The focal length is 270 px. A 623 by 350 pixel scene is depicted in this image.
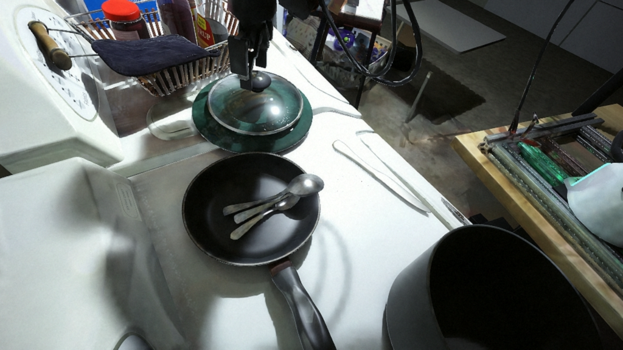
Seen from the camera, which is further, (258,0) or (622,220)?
(622,220)

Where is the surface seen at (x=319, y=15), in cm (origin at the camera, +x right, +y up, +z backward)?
(4.2, 87.9, -151.1)

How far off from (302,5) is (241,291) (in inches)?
15.18

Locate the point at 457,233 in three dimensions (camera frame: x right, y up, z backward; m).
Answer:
(0.178, -0.072, -0.336)

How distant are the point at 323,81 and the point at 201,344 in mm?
690

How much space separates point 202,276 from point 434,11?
215.0cm

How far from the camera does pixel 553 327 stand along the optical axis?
0.32m

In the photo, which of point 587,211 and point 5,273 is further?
point 587,211

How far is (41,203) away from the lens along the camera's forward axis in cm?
33.6

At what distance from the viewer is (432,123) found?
7.078 feet

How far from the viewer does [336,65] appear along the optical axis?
5.488 feet

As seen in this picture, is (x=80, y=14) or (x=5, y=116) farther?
(x=80, y=14)

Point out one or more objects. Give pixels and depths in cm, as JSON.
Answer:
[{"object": "silver knife", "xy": [346, 152], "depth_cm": 54.8}, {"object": "dark cloth", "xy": [140, 64], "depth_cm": 46.6}, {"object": "glass lid", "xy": [232, 103], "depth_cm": 51.8}, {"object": "brown basket", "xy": [59, 62], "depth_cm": 43.7}]

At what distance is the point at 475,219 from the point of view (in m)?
1.50

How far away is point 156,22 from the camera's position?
656mm

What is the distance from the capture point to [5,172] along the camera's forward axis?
91.9cm

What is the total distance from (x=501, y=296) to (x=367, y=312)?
192 mm

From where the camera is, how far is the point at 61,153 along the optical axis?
39.9 cm
